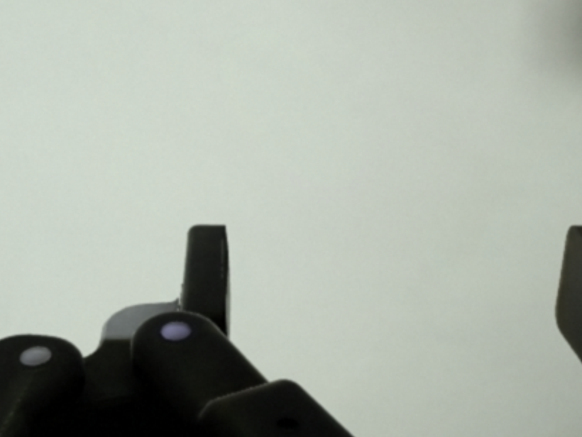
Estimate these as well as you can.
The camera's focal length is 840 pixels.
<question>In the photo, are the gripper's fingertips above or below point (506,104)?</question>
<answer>In the photo, the gripper's fingertips are below point (506,104).</answer>
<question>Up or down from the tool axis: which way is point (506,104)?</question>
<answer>Go down.</answer>
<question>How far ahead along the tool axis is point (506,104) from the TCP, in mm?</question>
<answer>Something like 222 millimetres.</answer>
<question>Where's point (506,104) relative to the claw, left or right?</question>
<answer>Right, judging by the image.</answer>
